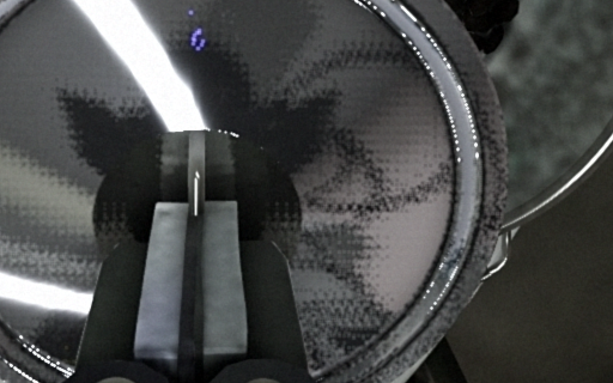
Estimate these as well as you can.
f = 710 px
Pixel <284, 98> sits 10.7cm from the camera.
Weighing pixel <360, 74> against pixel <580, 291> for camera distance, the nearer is pixel <360, 74>.
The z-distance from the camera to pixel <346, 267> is 12.3cm.
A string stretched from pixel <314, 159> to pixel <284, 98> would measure 1.1cm.
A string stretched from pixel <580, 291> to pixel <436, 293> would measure 115.9cm.
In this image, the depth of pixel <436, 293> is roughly 12.8cm.
